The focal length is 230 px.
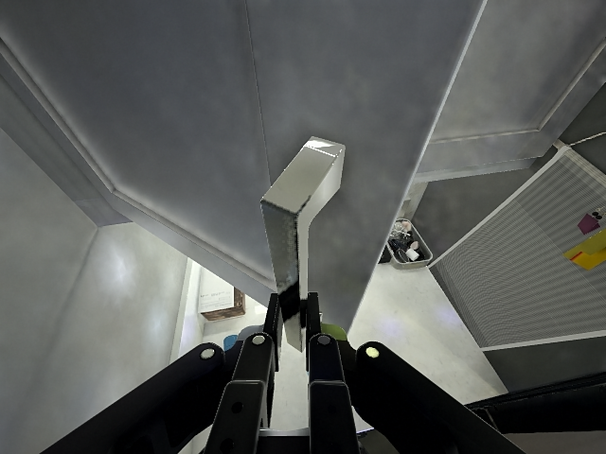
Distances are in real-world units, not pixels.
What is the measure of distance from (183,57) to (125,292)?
1.557 feet

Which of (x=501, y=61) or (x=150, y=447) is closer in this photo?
(x=150, y=447)

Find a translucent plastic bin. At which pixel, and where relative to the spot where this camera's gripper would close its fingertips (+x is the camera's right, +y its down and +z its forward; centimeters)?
(394, 262), offset (34.9, 8.6, 72.8)

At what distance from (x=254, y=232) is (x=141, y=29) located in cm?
11.6

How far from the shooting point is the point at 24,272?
0.867 feet

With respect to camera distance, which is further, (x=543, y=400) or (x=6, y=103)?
(x=543, y=400)

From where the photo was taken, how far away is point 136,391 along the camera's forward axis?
7.3cm

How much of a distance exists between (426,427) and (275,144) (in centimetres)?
10.5

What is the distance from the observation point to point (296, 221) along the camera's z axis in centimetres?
6.4

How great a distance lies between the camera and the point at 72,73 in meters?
0.159

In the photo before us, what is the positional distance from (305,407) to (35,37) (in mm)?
769

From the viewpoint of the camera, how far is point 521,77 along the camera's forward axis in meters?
0.329

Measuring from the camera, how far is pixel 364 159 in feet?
0.242

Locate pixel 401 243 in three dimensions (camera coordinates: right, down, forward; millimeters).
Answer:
(390, 66, 915)

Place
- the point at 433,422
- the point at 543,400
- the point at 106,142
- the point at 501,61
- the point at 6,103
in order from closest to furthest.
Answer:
the point at 433,422 → the point at 106,142 → the point at 6,103 → the point at 501,61 → the point at 543,400

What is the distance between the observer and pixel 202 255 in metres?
0.254

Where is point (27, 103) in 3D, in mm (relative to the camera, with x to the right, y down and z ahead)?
(-286, -128, 239)

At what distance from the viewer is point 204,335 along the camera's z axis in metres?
0.723
